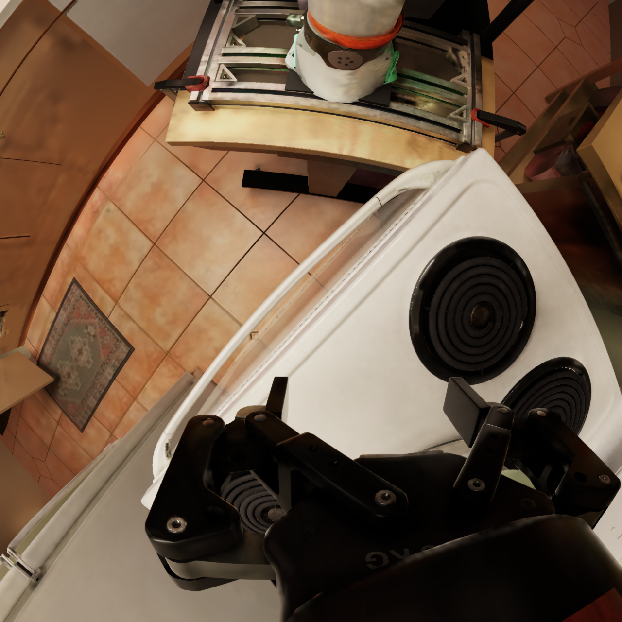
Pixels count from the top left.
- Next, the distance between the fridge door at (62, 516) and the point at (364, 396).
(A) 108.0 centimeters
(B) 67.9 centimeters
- (B) 67.9 centimeters
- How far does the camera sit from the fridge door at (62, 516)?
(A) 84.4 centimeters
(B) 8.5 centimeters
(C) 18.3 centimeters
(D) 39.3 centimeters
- (D) 39.3 centimeters
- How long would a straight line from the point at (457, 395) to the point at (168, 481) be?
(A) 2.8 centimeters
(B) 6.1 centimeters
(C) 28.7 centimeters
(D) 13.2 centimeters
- (D) 13.2 centimeters
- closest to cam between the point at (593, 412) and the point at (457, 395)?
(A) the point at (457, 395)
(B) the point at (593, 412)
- (A) the point at (457, 395)
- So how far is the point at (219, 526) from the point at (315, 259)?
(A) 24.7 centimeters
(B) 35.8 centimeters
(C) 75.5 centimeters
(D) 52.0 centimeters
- (B) 35.8 centimeters
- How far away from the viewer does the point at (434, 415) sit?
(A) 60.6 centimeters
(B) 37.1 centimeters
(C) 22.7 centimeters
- (B) 37.1 centimeters
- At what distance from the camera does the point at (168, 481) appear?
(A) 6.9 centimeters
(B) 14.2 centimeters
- (A) 6.9 centimeters
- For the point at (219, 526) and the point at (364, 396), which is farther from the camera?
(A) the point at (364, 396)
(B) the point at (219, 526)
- (A) the point at (364, 396)
